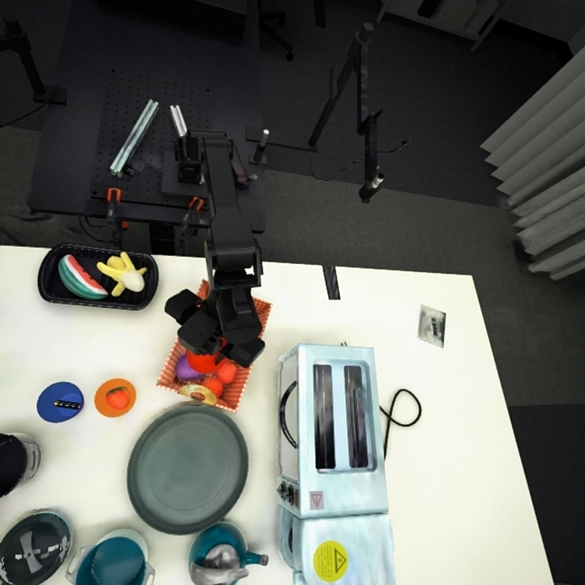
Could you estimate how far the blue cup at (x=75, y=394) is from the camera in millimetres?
772 mm

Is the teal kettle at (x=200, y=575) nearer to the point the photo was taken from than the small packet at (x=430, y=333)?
Yes

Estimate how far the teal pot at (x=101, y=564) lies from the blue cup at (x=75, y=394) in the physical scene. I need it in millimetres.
333 mm

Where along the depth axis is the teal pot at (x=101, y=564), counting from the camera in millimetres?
685 mm

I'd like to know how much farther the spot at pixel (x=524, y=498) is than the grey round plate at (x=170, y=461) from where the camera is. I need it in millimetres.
220 mm

